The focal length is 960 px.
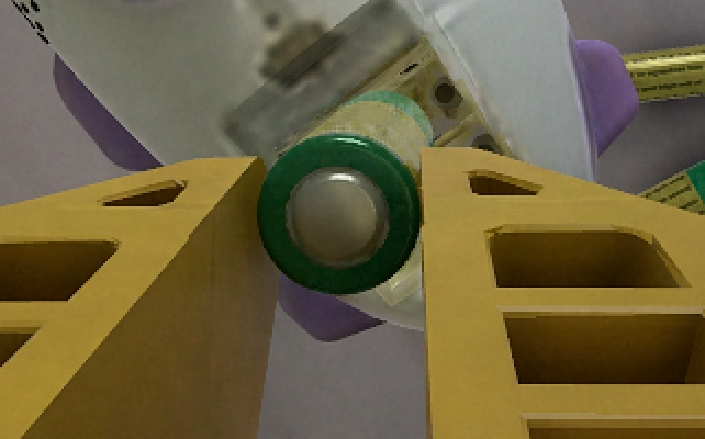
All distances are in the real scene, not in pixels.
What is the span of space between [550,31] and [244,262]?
0.091 m

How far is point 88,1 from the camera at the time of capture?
0.150m

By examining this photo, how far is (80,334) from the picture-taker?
0.174 ft

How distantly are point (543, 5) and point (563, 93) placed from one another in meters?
0.015

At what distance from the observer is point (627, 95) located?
6.43 inches

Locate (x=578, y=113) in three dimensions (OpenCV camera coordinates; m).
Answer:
(0.038, -0.018, 0.158)

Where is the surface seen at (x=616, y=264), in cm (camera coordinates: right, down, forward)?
(1.8, 0.3, 6.5)

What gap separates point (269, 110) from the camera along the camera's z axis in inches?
5.96

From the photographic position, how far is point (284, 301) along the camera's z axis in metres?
0.183

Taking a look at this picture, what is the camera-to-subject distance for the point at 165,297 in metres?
0.062

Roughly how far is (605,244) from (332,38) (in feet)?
0.285

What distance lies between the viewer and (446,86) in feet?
0.629

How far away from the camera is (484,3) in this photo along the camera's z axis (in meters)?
0.146

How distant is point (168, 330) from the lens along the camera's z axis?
0.062 metres

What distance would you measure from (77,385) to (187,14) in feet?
0.337

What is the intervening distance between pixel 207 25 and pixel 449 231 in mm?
90

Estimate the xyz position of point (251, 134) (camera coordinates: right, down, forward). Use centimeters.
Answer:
(-1.6, -1.3, 15.3)

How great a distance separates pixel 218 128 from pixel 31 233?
8.6 cm
